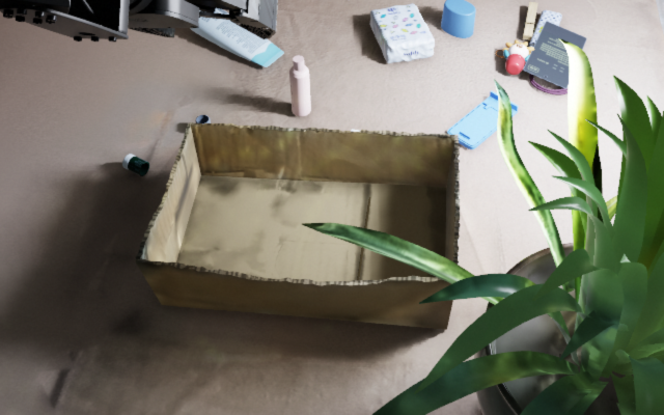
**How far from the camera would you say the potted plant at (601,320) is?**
about 421 mm

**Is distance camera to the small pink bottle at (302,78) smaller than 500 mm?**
no

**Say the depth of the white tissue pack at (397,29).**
about 915 mm

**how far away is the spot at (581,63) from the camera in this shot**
about 568 mm

